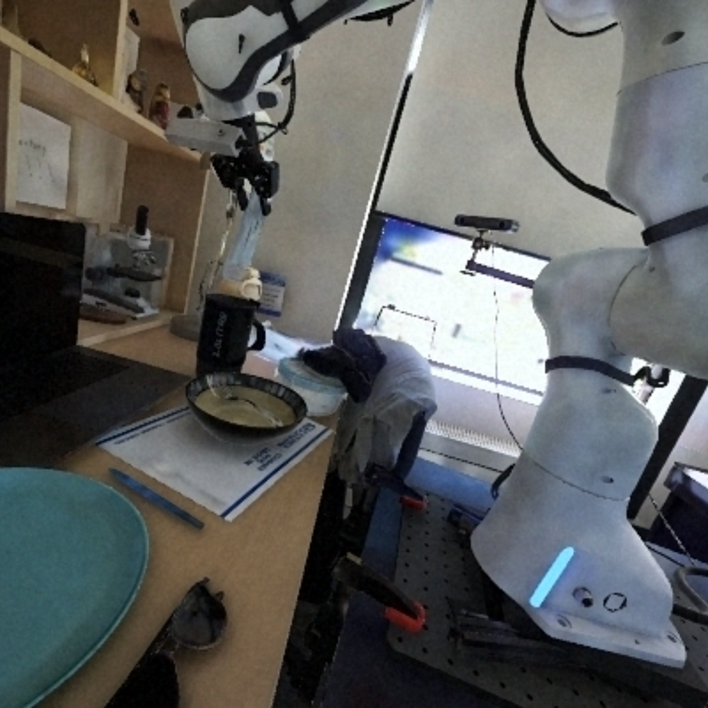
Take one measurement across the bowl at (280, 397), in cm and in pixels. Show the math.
Actual size: about 18.7 cm
Opposite edges: (187, 401), (304, 418)
Size in the image = sqrt((304 - 187)^2 + (418 - 401)^2) = 118 px
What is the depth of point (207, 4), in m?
0.41
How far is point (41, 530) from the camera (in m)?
0.35
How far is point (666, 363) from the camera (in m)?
0.34
